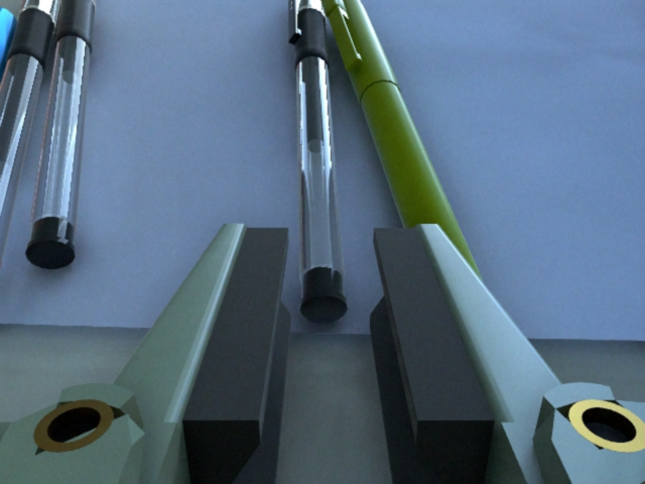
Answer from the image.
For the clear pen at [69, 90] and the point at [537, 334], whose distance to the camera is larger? the clear pen at [69, 90]
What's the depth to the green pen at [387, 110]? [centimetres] 14.1 cm
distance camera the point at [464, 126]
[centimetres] 15.5 cm
